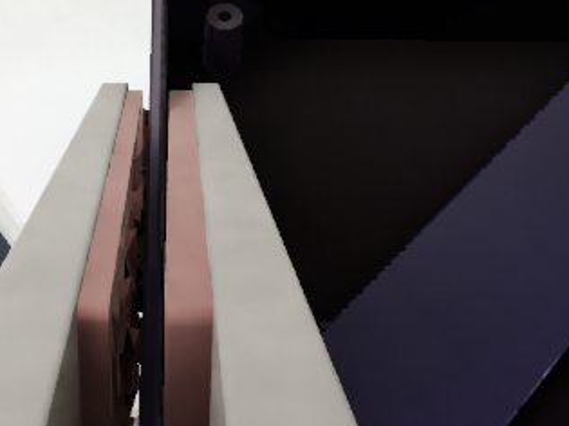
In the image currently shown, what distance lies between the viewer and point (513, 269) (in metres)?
0.103

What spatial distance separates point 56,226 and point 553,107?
9.2cm

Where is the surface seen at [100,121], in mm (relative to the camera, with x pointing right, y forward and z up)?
(-20, 75, 10)

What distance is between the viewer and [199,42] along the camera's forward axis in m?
0.123

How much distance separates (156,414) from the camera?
2.48 inches

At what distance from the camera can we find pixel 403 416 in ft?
0.295

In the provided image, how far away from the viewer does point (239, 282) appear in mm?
46

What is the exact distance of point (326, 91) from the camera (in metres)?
0.121

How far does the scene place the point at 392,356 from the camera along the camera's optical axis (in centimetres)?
9.4

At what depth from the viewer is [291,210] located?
0.353 ft

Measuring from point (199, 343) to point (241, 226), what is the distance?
0.038ft

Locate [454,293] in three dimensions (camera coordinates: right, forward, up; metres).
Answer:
(0.022, 0.100, -0.011)

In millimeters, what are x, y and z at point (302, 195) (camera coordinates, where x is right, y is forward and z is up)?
(2, 109, 3)

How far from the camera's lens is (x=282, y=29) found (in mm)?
124
